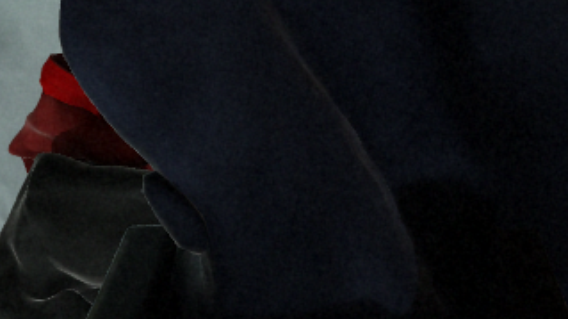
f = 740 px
Q: Point column 422, row 77 or point column 289, row 220: which one is farther away from the camera?
A: point column 422, row 77
Q: Point column 378, row 50 or point column 332, row 314: which one is farther away from the camera?
A: point column 378, row 50
Q: Point column 143, row 132 or point column 533, row 68: which one is farther away from the camera?
A: point column 533, row 68
Q: How far away does point column 180, row 300 sit from the point where this was shot? (in mm)
A: 104
Q: If you stretched a string from point column 180, row 300 straight to point column 289, row 220, how long would it be? (in mm)
A: 25
